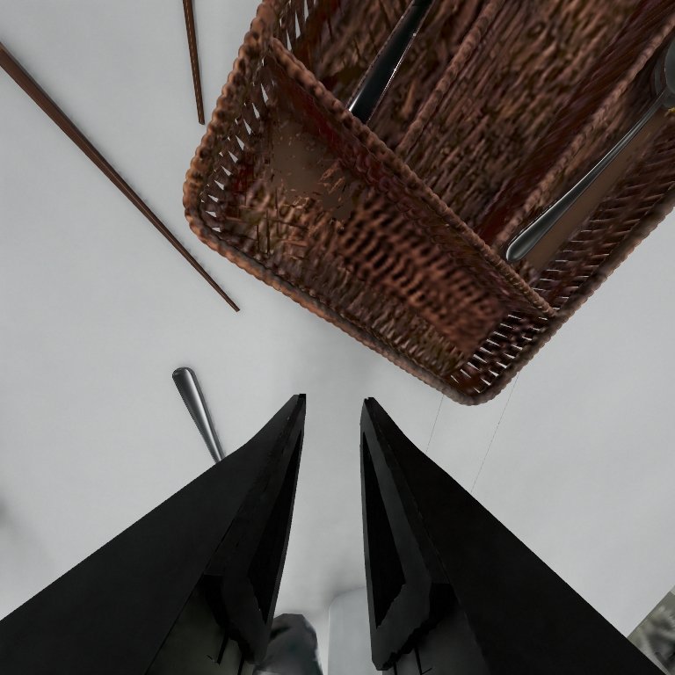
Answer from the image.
Judge whether the wooden chopstick at pixel (56, 117) lies more than 2in away from the camera.
a. Yes b. No
Answer: a.
How far does the camera sit from the silver knife at pixel (407, 32)?
a. 16.9in b. 5.1in c. 11.3in d. 7.5in
Answer: b.
Calculate the distance from the silver knife at pixel (407, 32) to the wooden chopstick at pixel (56, 117).
a. 12.9in b. 8.1in
Answer: b.
What depth would a depth sensor at the camera report for the silver spoon at pixel (669, 74)?
a. 14.5in b. 23.3in c. 5.6in d. 9.1in
Answer: c.
The silver spoon at pixel (669, 74) to the surface at (485, 323), how far?
a. 3.5in b. 7.3in
Answer: b.
Estimate the distance from the camera to the surface at (485, 323).
a. 12.9in b. 2.9in c. 7.8in d. 4.8in
Answer: c.
What's the distance to the surface at (460, 140) from the camera position?
a. 8.7in b. 6.0in c. 4.2in d. 2.9in
Answer: b.
